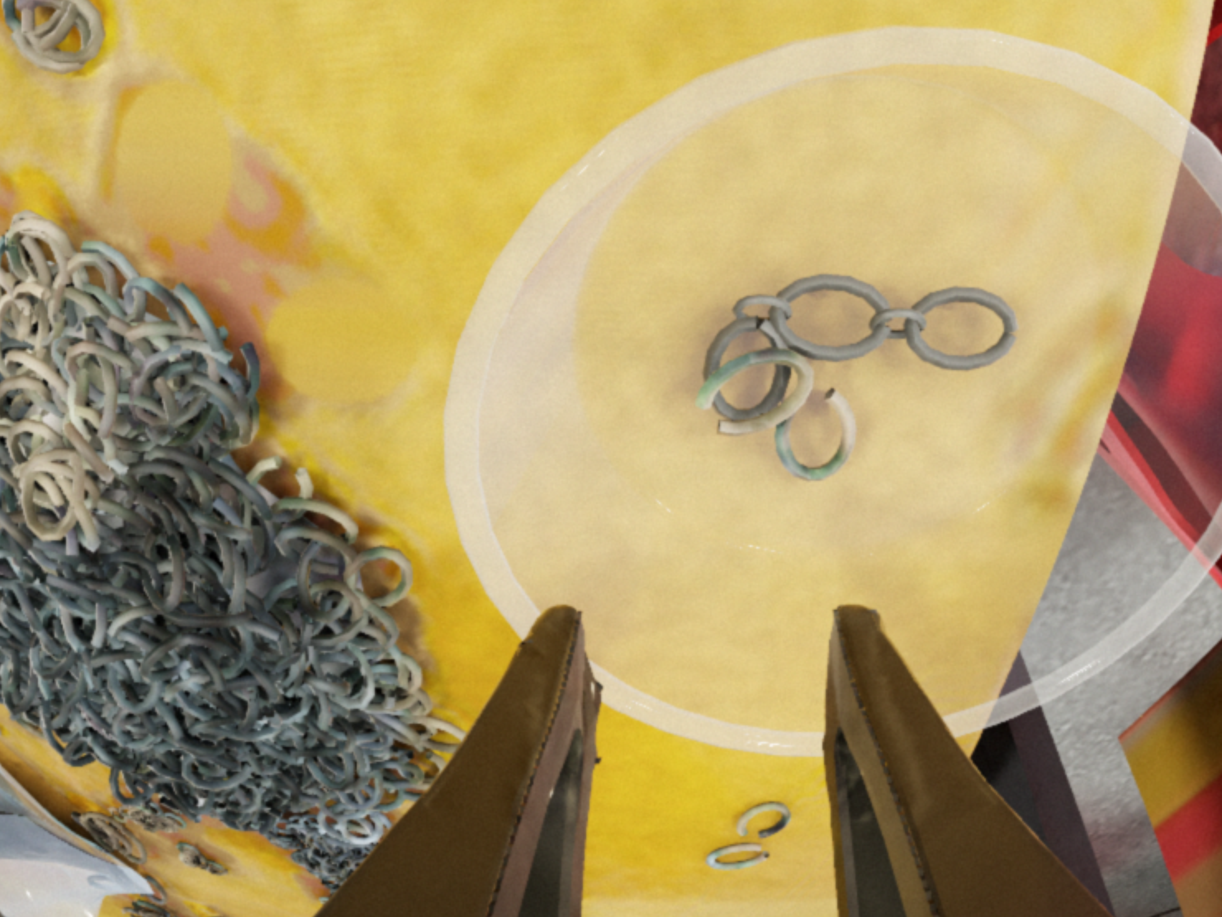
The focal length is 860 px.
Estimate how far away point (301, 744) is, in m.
0.17
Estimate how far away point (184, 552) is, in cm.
14.6
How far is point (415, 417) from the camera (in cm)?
14.9
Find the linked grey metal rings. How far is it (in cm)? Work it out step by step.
Location: (852, 351)
Edges: (718, 330), (1015, 317)
Span in the image = √((1015 - 718)² + (330 - 317)²) = 297 px
True span ≈ 4.9 cm
Depth = focal length × true span / span in the image = 860 × 4.9 / 297 = 14.2 cm
